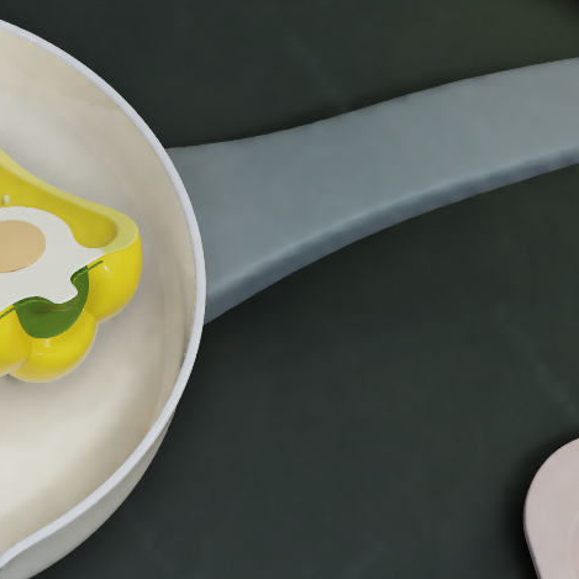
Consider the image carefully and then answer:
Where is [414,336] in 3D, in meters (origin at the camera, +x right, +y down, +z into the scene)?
(0.023, 0.009, 0.510)

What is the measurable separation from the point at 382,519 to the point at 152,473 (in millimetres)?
41

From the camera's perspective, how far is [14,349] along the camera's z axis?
0.468 metres

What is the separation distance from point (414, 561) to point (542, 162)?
74mm

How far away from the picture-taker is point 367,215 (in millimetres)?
485

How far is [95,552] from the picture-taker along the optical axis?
0.479 metres

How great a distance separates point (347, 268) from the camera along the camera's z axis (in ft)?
1.693

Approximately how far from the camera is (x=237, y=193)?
48.8cm

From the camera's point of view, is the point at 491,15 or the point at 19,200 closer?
the point at 19,200

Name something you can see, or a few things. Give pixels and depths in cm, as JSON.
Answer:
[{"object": "toy food", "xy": [15, 310], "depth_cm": 46.9}]

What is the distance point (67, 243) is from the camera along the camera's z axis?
478mm

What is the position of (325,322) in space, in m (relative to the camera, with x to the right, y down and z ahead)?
(0.007, 0.006, 0.509)

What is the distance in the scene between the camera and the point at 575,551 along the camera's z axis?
0.479 m

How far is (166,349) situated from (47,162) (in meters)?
0.046

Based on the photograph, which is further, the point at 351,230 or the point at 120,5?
the point at 120,5

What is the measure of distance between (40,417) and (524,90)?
10.4 centimetres

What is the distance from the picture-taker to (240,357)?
0.503 meters

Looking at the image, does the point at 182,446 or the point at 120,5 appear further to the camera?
the point at 120,5
